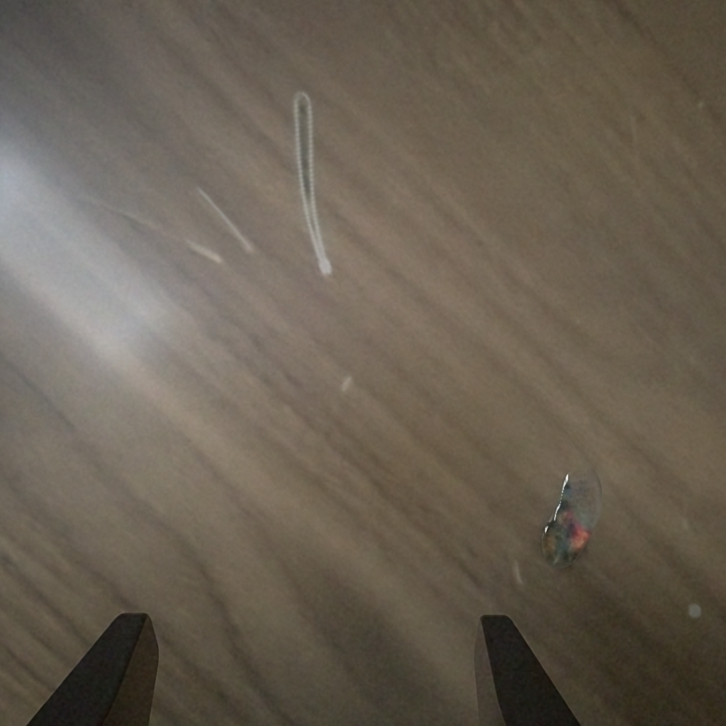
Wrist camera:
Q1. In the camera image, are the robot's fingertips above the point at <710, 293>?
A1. No.

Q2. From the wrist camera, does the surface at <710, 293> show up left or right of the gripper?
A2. Easy: right.

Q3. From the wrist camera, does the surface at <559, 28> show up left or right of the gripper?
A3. Easy: right.

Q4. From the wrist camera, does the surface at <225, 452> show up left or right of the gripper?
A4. Easy: left.

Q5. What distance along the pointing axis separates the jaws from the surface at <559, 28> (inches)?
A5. Close to 4.5 in.

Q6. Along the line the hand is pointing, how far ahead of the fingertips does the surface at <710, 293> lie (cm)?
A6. 9.3 cm from the fingertips.

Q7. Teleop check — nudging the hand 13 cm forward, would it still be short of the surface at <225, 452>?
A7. No

